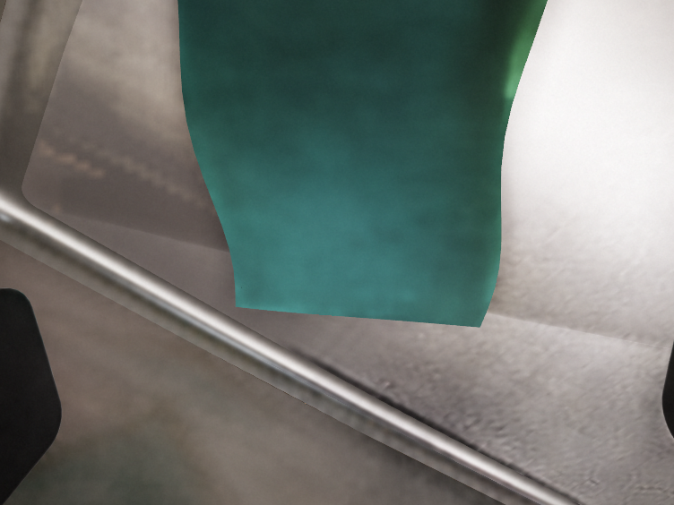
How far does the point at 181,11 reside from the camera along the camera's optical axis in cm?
10.7

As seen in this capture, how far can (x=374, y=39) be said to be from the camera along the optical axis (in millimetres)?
105

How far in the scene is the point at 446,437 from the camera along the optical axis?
19.5cm

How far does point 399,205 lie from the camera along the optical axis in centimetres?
12.7

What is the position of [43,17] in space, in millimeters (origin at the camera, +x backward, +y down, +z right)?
(-124, -53, -66)

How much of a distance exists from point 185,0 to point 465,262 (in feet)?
0.28

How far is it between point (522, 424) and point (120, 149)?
0.16 meters

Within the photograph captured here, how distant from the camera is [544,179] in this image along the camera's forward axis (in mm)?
132

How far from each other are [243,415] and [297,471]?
0.02 meters

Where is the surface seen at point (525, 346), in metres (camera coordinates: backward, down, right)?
(-0.168, 0.030, 0.061)

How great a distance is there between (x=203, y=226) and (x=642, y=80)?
0.390 feet

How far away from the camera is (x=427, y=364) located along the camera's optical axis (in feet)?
0.58

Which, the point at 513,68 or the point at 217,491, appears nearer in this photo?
the point at 513,68

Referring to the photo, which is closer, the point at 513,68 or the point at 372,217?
the point at 513,68

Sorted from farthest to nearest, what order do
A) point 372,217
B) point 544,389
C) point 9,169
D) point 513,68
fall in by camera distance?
point 544,389
point 9,169
point 372,217
point 513,68

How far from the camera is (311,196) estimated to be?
12.9 centimetres

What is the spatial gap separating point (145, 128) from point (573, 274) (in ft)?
0.41

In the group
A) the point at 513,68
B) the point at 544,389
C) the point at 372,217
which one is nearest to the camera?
the point at 513,68

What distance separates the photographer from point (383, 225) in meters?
0.13

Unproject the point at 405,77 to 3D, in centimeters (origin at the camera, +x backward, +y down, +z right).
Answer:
(-10.8, -3.6, 1.4)

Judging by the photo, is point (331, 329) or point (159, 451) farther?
point (331, 329)

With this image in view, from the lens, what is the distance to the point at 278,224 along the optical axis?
135 mm

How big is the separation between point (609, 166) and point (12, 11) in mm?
142
